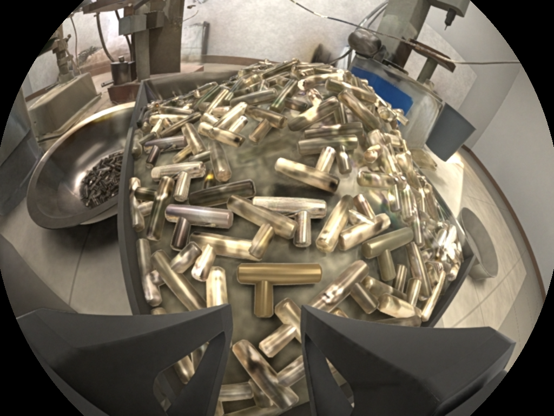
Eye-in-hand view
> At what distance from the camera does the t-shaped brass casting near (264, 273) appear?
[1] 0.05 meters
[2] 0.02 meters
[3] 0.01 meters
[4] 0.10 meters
[4]
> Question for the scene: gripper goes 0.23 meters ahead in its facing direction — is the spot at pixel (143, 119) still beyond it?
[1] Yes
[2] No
[2]
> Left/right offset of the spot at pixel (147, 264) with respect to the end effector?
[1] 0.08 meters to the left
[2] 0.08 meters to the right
[1]
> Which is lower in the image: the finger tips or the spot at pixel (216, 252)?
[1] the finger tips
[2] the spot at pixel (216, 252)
[1]
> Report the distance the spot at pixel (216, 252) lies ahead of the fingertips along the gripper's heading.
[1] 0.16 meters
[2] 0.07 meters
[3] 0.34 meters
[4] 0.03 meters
[4]
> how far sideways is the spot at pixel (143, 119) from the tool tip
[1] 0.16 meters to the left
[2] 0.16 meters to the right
[1]
